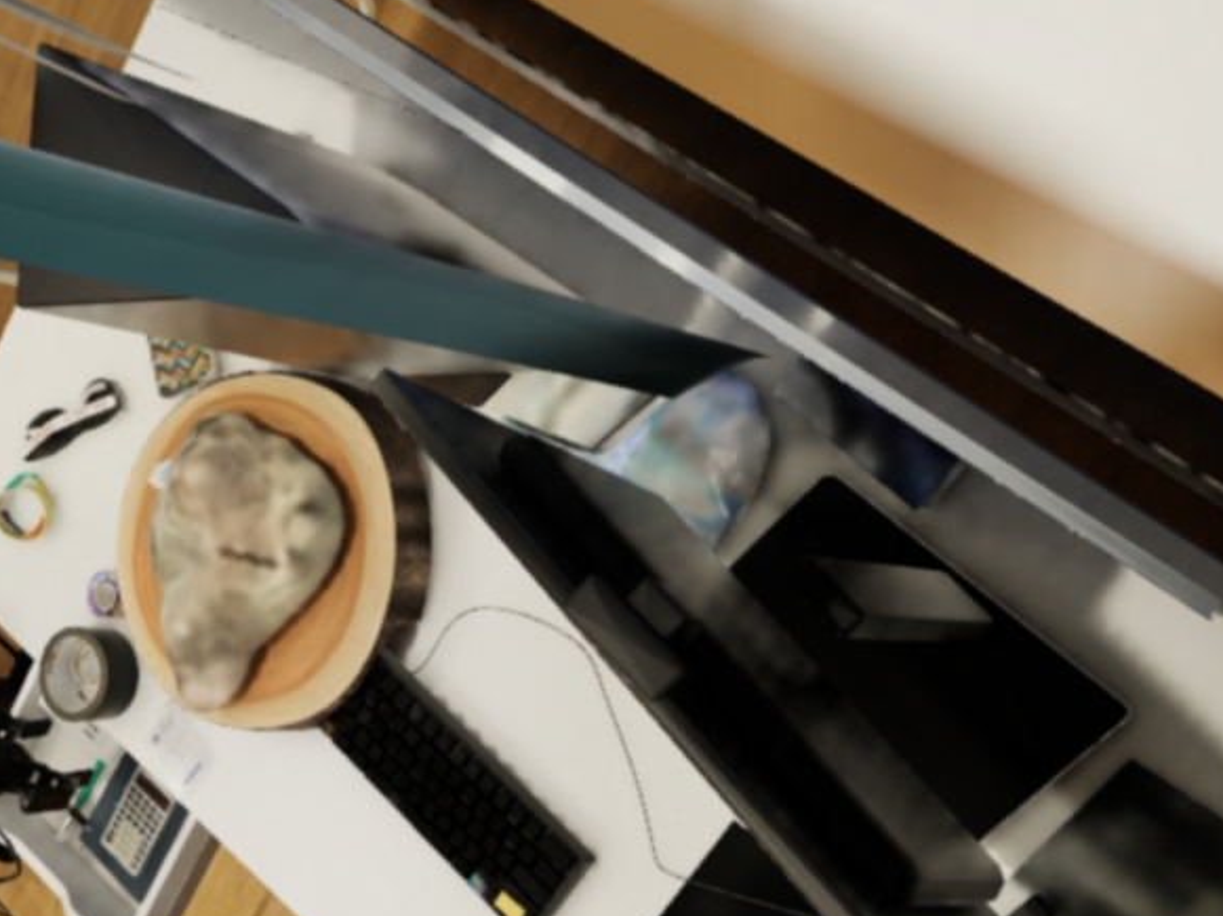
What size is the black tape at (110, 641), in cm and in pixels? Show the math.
True span ≈ 10.6 cm
Edges: (40, 674), (138, 674)
Span in the image = 138 − 40 = 98 px
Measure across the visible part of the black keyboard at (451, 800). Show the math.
True span ≈ 10.1 cm
Edges: (418, 833), (494, 758)
Span in the image = √((494 − 418)² + (833 − 758)²) = 107 px
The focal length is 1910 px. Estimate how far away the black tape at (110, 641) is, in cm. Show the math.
Depth = focal length × true span / span in the image = 1910 × 10.6 / 98 = 206.6 cm
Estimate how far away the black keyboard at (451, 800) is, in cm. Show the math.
Depth = focal length × true span / span in the image = 1910 × 10.1 / 107 = 180.3 cm
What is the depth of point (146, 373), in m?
1.97
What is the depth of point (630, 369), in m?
1.39
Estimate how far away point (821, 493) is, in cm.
153.4
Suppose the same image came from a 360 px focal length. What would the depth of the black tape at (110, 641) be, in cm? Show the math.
Depth = focal length × true span / span in the image = 360 × 10.6 / 98 = 38.9 cm
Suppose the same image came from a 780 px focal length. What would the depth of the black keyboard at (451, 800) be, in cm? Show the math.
Depth = focal length × true span / span in the image = 780 × 10.1 / 107 = 73.6 cm
